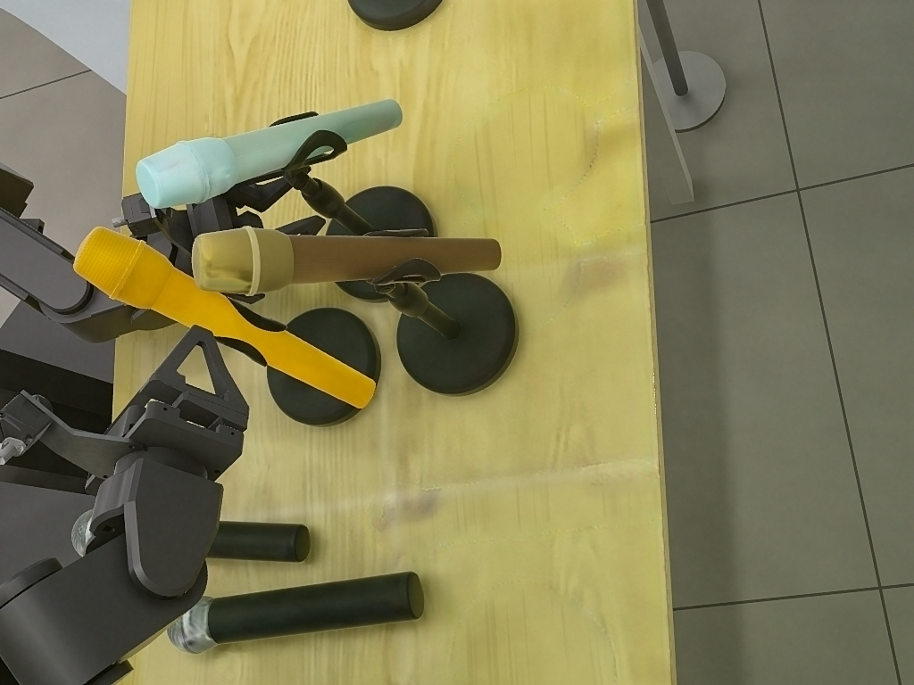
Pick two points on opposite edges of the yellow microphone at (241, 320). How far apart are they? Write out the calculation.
Physical size ≈ 22.5 cm
Endpoints: (78, 248), (362, 373)
Size in pixels = sqrt((362 - 78)^2 + (373 - 248)^2) = 310 px
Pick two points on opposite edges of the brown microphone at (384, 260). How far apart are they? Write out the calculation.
Physical size ≈ 22.0 cm
Endpoints: (192, 260), (500, 260)
Size in pixels = 500 - 192 = 308 px
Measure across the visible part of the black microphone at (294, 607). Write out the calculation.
Physical size ≈ 3.9 cm
Endpoints: (291, 587), (298, 634)
Size in pixels = sqrt((298 - 291)^2 + (634 - 587)^2) = 48 px
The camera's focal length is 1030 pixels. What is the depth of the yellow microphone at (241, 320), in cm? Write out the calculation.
Distance = focal length * physical size / size in pixels = 1030 * 22.5 / 310 = 74.8 cm
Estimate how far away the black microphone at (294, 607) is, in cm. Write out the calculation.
Distance = focal length * physical size / size in pixels = 1030 * 3.9 / 48 = 83.7 cm
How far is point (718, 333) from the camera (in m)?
1.576
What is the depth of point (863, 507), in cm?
144.8
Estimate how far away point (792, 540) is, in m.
1.470
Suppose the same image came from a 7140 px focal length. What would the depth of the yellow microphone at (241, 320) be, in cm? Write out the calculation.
Distance = focal length * physical size / size in pixels = 7140 * 22.5 / 310 = 518.2 cm
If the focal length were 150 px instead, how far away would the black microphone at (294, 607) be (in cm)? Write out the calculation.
Distance = focal length * physical size / size in pixels = 150 * 3.9 / 48 = 12.2 cm
